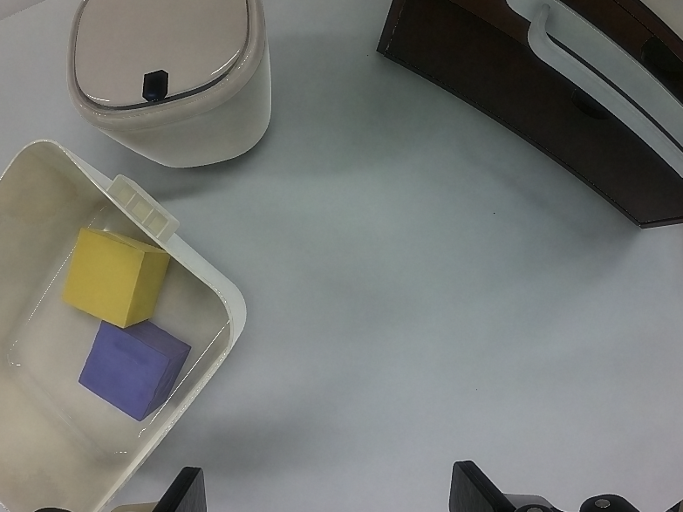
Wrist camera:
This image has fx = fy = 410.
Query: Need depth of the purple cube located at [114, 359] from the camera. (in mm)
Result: Around 267mm
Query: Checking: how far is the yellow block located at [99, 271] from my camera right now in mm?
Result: Around 266mm
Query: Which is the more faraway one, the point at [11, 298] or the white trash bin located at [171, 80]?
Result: The point at [11, 298]
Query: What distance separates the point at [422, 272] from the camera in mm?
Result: Around 355mm
